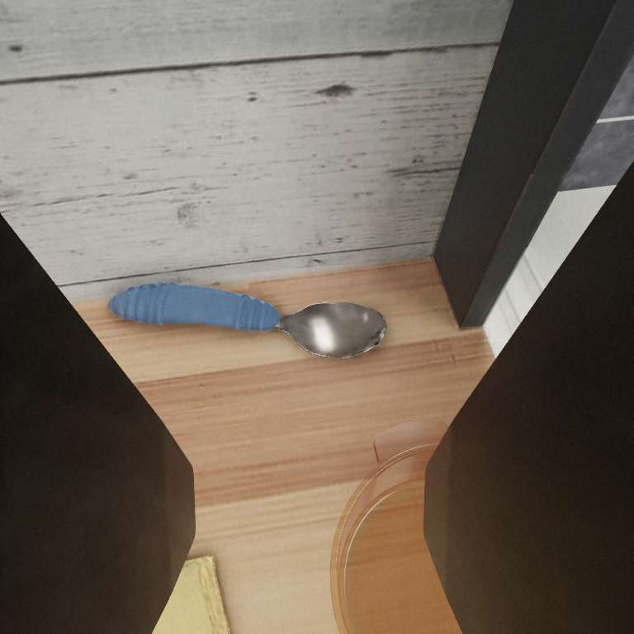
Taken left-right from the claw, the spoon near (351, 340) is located 0.7 inches to the right.
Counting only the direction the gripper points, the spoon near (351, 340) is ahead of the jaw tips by 6.5 inches.
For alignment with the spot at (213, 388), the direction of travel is left.
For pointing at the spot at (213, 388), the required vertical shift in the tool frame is down.
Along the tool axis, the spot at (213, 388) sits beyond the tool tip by 6.0 inches.
